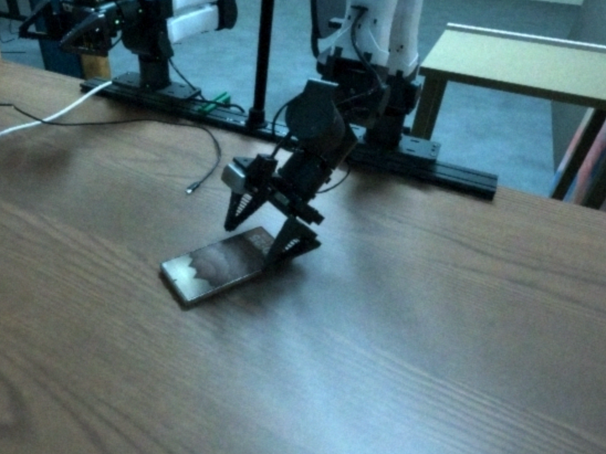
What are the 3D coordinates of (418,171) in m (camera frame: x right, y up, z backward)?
(0.198, 0.097, -0.813)

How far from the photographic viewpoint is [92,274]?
560 mm

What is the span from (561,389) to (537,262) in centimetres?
21.3

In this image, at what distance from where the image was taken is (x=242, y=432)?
427mm

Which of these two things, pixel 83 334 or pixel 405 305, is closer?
pixel 83 334

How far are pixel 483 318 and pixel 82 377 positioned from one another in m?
0.46

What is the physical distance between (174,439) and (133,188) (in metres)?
0.43

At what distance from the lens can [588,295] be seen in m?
0.63

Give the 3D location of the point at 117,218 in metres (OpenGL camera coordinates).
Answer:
(-0.279, 0.013, -0.656)

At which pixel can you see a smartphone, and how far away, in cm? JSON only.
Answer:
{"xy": [201, 277], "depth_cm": 56.3}

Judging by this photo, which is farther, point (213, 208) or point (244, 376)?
point (213, 208)

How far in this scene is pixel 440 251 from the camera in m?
0.67

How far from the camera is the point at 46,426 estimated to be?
40.4cm

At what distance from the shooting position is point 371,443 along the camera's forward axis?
0.44 meters

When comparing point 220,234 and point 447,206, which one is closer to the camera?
point 220,234

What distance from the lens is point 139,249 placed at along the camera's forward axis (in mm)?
608

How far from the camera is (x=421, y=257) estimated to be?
2.156 ft

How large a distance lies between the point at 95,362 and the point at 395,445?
309 mm
